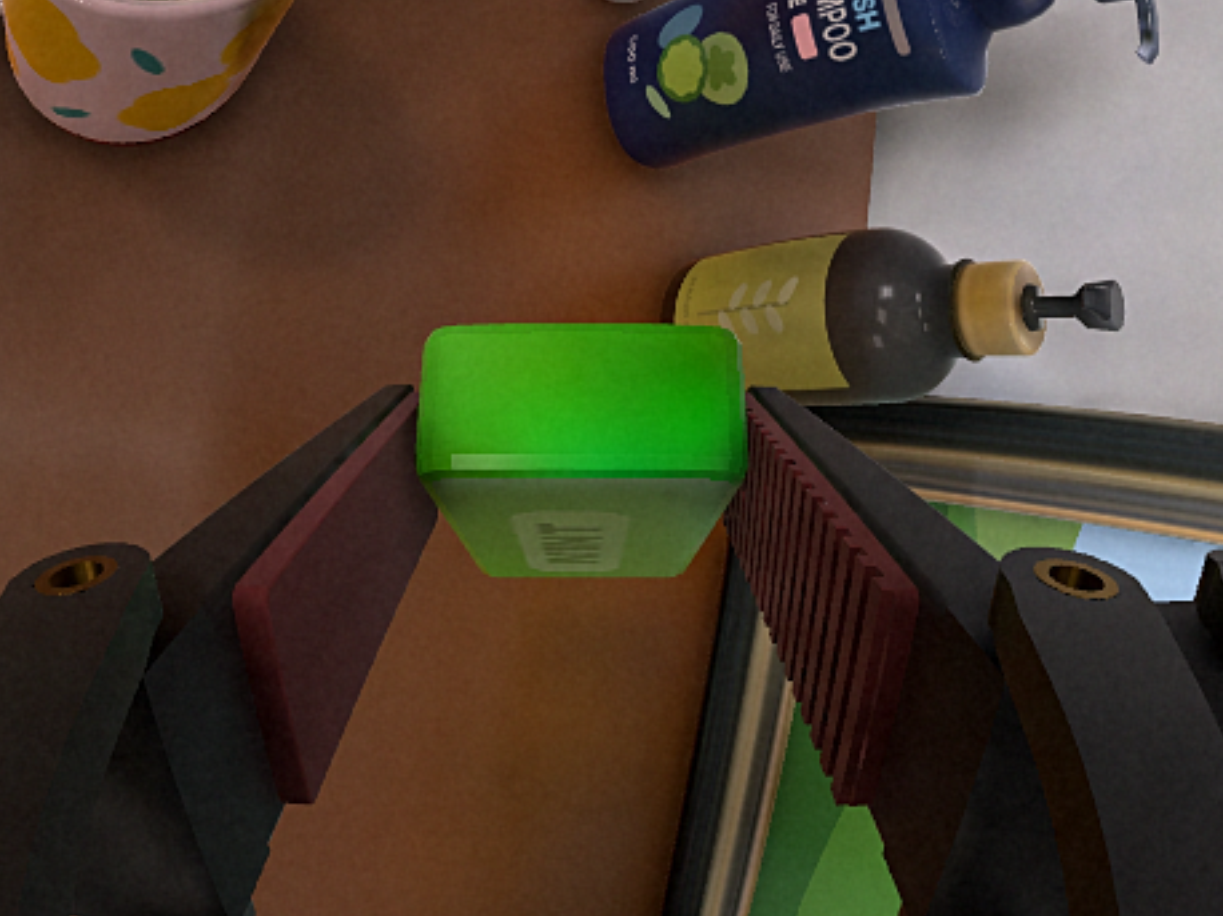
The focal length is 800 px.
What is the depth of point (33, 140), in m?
0.202
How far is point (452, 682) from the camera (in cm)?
33.8
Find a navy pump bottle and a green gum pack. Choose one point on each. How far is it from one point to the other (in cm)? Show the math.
Navy pump bottle: at (738, 73), depth: about 27.4 cm
Green gum pack: at (628, 447), depth: about 10.4 cm
Offset across the image: about 18.2 cm
Depth offset = 27.4 - 10.4 = 17.0 cm
Distance = sqrt(offset across the image^2 + depth offset^2) = sqrt(18.2^2 + 17.0^2) = 24.9 cm
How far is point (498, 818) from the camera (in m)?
0.362
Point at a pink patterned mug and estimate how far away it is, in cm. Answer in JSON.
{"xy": [54, 4], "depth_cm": 13.1}
